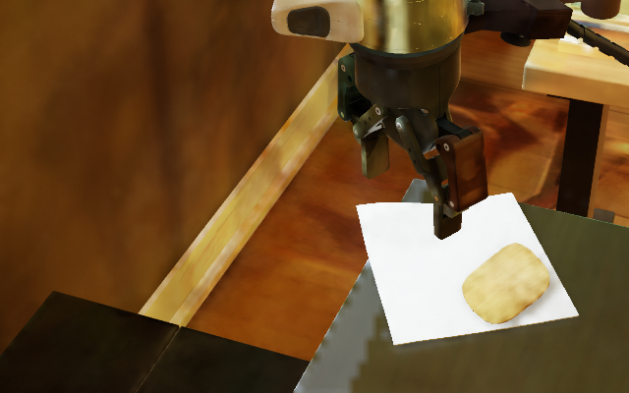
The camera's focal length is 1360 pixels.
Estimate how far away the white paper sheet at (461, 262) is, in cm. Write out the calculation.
True span ≈ 16.4 cm
Edges: (374, 276), (543, 249)
Span in pixels = sqrt((543 - 374)^2 + (276 - 249)^2) = 171 px
Depth = focal length * true span / span in pixels = 1360 * 16.4 / 171 = 130.4 cm
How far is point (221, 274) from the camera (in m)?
2.361
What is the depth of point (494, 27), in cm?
92.8
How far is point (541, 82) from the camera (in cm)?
146.5
